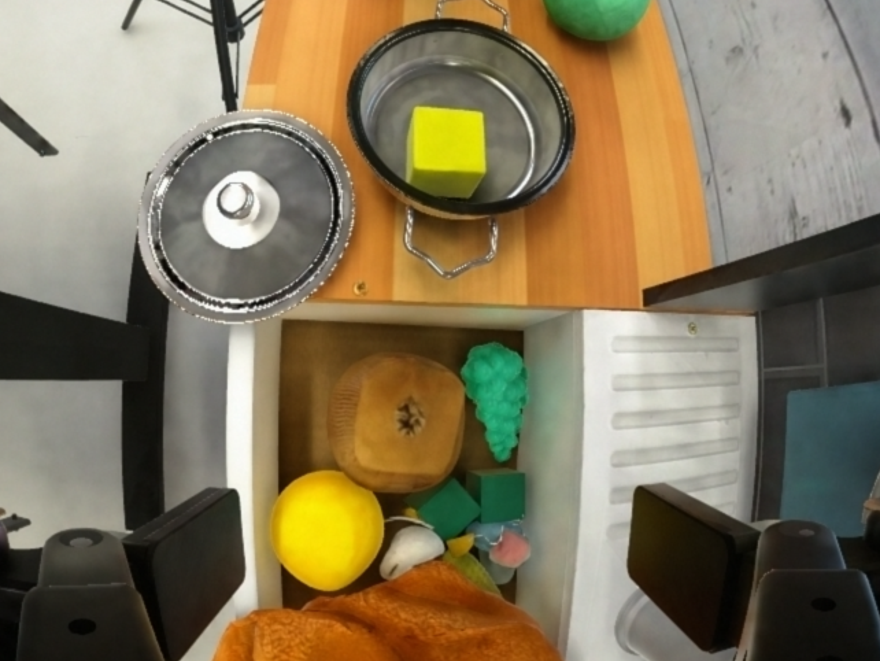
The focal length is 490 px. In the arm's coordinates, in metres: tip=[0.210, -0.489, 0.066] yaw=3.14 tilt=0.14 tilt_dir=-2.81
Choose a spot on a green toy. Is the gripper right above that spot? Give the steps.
Green toy: at (492, 392)
Going straight down, the gripper lands at: (393, 449)
Error right in the picture ≈ 0.059 m
Error up in the picture ≈ 0.026 m
Picture right, in the arm's axes = (cos(yaw), sin(yaw)) = (cos(3.14), sin(3.14)) = (-1.000, 0.002)
Picture up, in the arm's axes = (-sin(yaw), cos(yaw)) = (-0.002, -1.000)
Move = error right × picture right + error up × picture up = 0.059 × (-1.000, 0.002) + 0.026 × (-0.002, -1.000) = (-0.059, -0.026) m
Target = tip + move = (0.210, -0.489) + (-0.059, -0.026) = (0.151, -0.515) m
Distance to move = √((-0.059)² + (-0.026)²) = 0.064 m
Lined up (within 0.02 m)? 0.064 ≥ 0.02, so no
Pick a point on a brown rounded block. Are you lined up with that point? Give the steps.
Brown rounded block: at (413, 435)
Going straight down, the gripper lands at: (393, 449)
Error right in the picture ≈ 0.009 m
Error up in the picture ≈ 0.007 m
Picture right, in the arm's axes = (cos(yaw), sin(yaw)) = (cos(3.14), sin(3.14)) = (-1.000, 0.002)
Picture up, in the arm's axes = (-sin(yaw), cos(yaw)) = (-0.002, -1.000)
Move = error right × picture right + error up × picture up = 0.009 × (-1.000, 0.002) + 0.007 × (-0.002, -1.000) = (-0.009, -0.007) m
Target = tip + move = (0.210, -0.489) + (-0.009, -0.007) = (0.201, -0.496) m
Distance to move = √((-0.009)² + (-0.007)²) = 0.011 m
Lined up (within 0.02 m)? 0.011 < 0.02, so yes
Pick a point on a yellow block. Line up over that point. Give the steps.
Yellow block: at (455, 143)
Going straight down, the gripper lands at: (393, 449)
Error right in the picture ≈ 0.019 m
Error up in the picture ≈ 0.127 m
Picture right, in the arm's axes = (cos(yaw), sin(yaw)) = (cos(3.14), sin(3.14)) = (-1.000, 0.002)
Picture up, in the arm's axes = (-sin(yaw), cos(yaw)) = (-0.002, -1.000)
Move = error right × picture right + error up × picture up = 0.019 × (-1.000, 0.002) + 0.127 × (-0.002, -1.000) = (-0.019, -0.127) m
Target = tip + move = (0.210, -0.489) + (-0.019, -0.127) = (0.191, -0.616) m
Distance to move = √((-0.019)² + (-0.127)²) = 0.128 m
Lined up already (within 0.02 m)? 0.128 ≥ 0.02, so no
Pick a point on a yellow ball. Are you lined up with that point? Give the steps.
Yellow ball: at (311, 523)
Going straight down, the gripper lands at: (393, 449)
Error right in the picture ≈ -0.041 m
Error up in the picture ≈ -0.037 m
Picture right, in the arm's axes = (cos(yaw), sin(yaw)) = (cos(3.14), sin(3.14)) = (-1.000, 0.002)
Picture up, in the arm's axes = (-sin(yaw), cos(yaw)) = (-0.002, -1.000)
Move = error right × picture right + error up × picture up = -0.041 × (-1.000, 0.002) + (-0.037) × (-0.002, -1.000) = (0.041, 0.037) m
Target = tip + move = (0.210, -0.489) + (0.041, 0.037) = (0.251, -0.452) m
Distance to move = √(0.041² + 0.037²) = 0.055 m
Lined up (within 0.02 m)? 0.055 ≥ 0.02, so no
